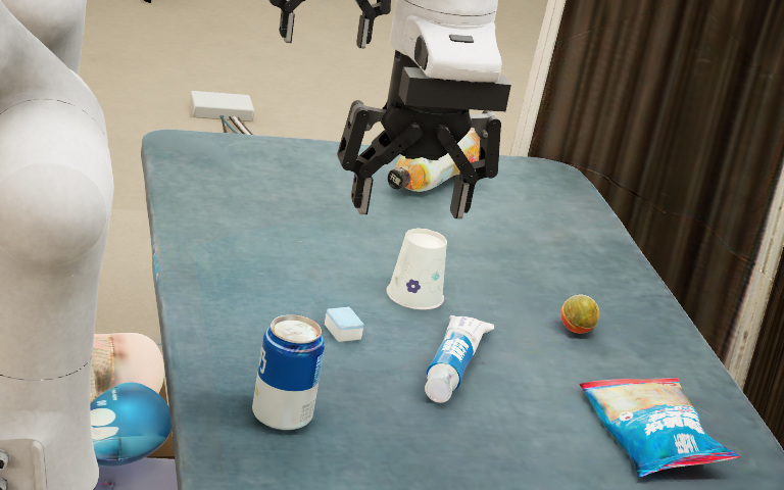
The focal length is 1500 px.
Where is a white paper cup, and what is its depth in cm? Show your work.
Position in the image: (408, 287)
Opposite edges: (414, 309), (419, 228)
Size in the image = sqrt((419 - 414)^2 + (309 - 228)^2) = 81 px
True size ≈ 10.3 cm
Distance = focal length * true size / size in the image = 1500 * 10.3 / 81 = 190.7 cm
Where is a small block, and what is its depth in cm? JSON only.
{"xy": [349, 328], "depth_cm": 177.9}
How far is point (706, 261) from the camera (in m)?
2.570
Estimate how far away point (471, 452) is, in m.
1.623
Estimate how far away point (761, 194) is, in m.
2.519
